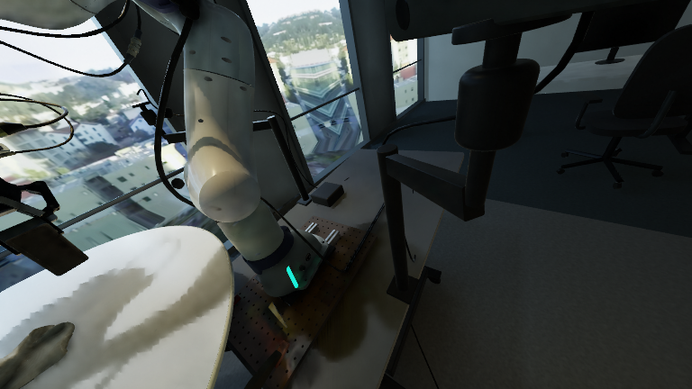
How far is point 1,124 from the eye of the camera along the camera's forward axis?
32.2 cm

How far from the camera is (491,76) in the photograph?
0.094 meters

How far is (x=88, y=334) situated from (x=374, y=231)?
69.2 cm

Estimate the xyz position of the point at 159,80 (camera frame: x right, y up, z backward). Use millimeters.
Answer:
(-1354, 829, -1456)

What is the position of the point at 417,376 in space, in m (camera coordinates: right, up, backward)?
(0.371, -0.946, -1.037)

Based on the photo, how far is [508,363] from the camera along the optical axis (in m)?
1.004

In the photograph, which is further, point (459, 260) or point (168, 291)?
point (459, 260)

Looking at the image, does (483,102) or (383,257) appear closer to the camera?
(483,102)

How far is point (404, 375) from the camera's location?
1.054 metres

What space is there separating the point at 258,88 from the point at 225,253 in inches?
78.91

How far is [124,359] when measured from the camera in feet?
1.087

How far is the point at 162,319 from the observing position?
377mm

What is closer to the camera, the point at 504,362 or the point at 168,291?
the point at 168,291

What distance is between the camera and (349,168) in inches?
44.84

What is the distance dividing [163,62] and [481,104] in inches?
84.29

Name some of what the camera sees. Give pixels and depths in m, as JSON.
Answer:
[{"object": "beige cloth", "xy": [42, 342], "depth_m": 0.390}, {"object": "dark rectangular slab", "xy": [38, 238], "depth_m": 0.367}]

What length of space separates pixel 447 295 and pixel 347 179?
1032 millimetres

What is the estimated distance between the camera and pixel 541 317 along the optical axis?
1121 mm
